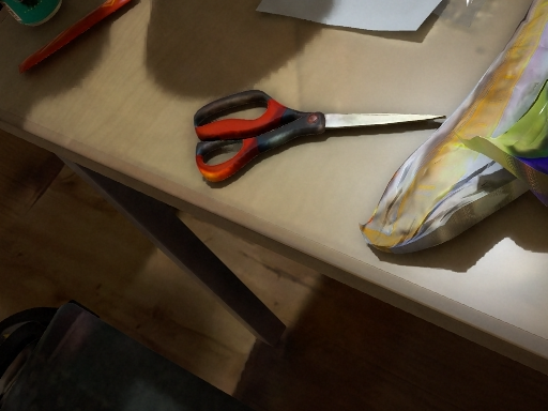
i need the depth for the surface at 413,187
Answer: 52.5 centimeters
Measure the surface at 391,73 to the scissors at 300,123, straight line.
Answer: 7.9 centimeters
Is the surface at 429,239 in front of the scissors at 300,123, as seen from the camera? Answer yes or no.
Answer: yes
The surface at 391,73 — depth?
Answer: 61.1 centimeters
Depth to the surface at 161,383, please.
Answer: 89.4 centimeters
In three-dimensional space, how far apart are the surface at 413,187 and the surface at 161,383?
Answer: 47.6 centimeters
